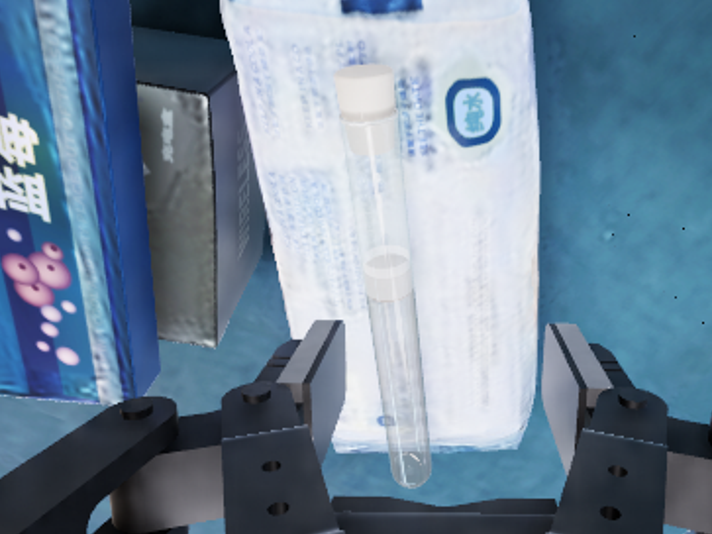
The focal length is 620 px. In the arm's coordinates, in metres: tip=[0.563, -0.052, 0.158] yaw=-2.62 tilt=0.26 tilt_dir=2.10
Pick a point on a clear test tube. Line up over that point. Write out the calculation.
Clear test tube: at (395, 352)
Where the gripper would land: (446, 190)
Offset right in the image: about -0.020 m
Offset up in the image: about -0.065 m
Image right, in the arm's axes = (cos(yaw), sin(yaw)) = (cos(-2.62), sin(-2.62)) = (-0.867, -0.498)
Image up, in the arm's axes = (-sin(yaw), cos(yaw)) = (0.498, -0.867)
Move = offset right * image right + offset up * image up = -0.020 * (-0.867, -0.498) + (-0.065) * (0.498, -0.867) = (-0.015, 0.066) m
New position = tip + move = (0.563, -0.052) + (-0.015, 0.066) = (0.548, 0.014) m
Distance to move = sqrt((-0.015)^2 + 0.066^2) = 0.068 m
Lined up before moving (within 0.02 m)? 0.068 >= 0.02, so no
